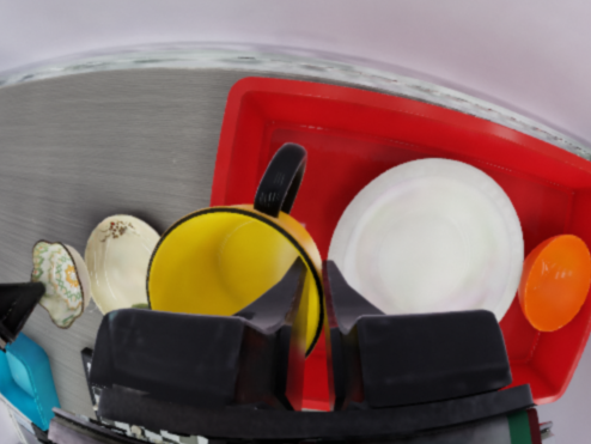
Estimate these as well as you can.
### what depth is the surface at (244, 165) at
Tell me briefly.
Looks like 26.9 cm.

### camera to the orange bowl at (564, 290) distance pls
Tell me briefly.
The orange bowl at (564, 290) sits about 25.7 cm away.

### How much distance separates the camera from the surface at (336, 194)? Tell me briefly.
Approximately 30.4 cm.

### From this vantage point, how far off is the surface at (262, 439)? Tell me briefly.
Close to 6.2 cm.

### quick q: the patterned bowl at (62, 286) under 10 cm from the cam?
nope

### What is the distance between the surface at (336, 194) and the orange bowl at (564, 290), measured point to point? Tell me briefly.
They're about 31.2 cm apart.

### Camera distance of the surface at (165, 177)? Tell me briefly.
The surface at (165, 177) sits about 32.5 cm away.

